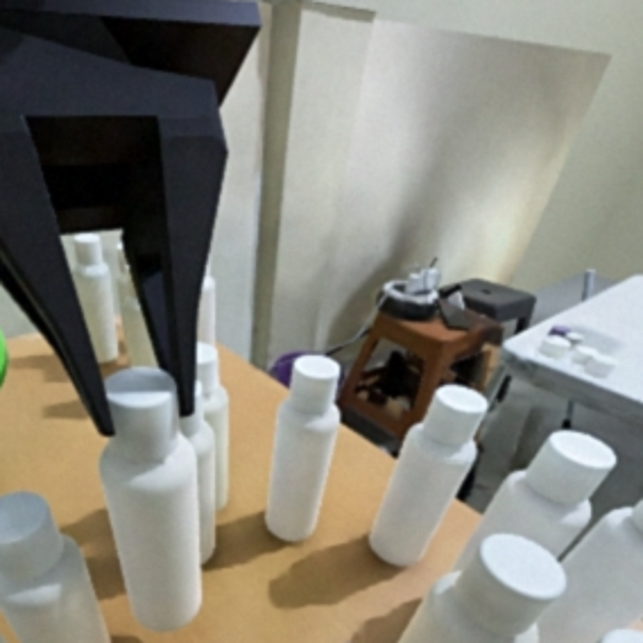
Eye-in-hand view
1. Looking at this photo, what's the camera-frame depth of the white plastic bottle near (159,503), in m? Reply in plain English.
It's roughly 0.131 meters from the lens.
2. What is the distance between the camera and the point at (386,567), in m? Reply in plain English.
I'd say 0.275 meters.
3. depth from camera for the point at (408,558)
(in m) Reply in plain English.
I'd say 0.273 meters.
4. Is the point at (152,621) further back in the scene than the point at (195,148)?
yes
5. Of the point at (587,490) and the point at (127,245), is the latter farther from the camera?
no
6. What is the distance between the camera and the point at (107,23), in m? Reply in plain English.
The camera is 0.124 meters from the point at (107,23).
